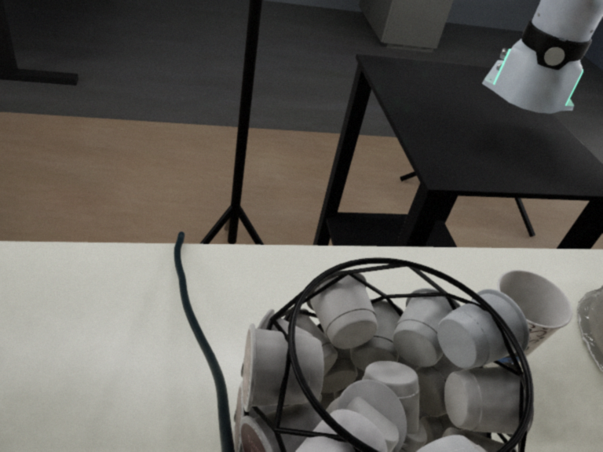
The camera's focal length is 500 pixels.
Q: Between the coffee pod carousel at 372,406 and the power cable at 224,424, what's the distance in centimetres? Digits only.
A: 10.5
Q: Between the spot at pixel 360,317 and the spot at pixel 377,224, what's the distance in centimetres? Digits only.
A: 141.7
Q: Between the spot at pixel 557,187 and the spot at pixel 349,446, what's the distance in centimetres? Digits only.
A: 95.9
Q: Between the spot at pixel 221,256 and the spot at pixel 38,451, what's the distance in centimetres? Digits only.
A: 31.0
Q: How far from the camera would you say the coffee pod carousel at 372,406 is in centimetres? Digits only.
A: 32.3
